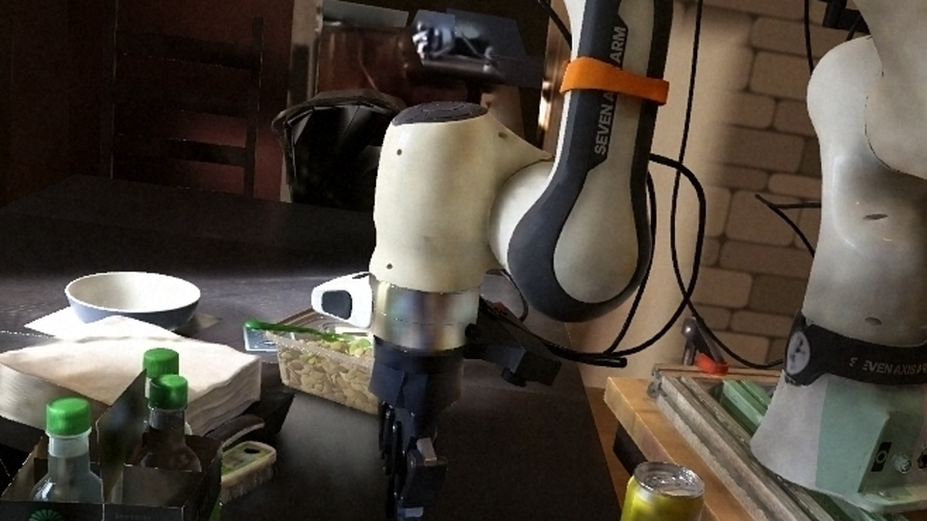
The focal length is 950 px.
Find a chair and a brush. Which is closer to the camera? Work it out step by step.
Chair: at (248, 165), depth ≈ 259.0 cm
Brush: at (258, 458), depth ≈ 87.2 cm
Depths: 87.2 < 259.0
Answer: brush
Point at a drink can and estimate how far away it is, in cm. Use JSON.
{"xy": [668, 494], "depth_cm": 67.0}
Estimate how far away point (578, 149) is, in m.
0.628
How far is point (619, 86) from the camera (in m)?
0.619
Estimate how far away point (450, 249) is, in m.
0.701
